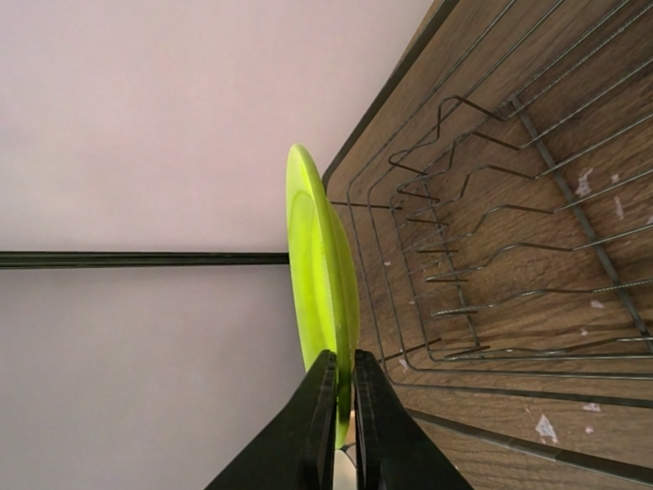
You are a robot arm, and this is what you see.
(1) The grey wire dish rack at pixel (589, 399) is how far from the camera? Round it. Write numbers in words.
Solution: Twelve centimetres.
(2) Quick check: how far is the spot at (520, 437) from the grey wire dish rack at pixel (589, 399)? Round it. Write numbers in words.
Solution: Fourteen centimetres.
(3) How far is the spot at (471, 229) to the spot at (544, 433)? Round it. Write numbers in words.
Solution: Eighteen centimetres.
(4) What is the distance between the camera and the spot at (615, 91)? Round it. Write numbers in words.
Solution: Seventeen centimetres.
(5) Tell me which of the spot at (471, 229) and the spot at (584, 408) sits nearer to the lens.
Solution: The spot at (584, 408).
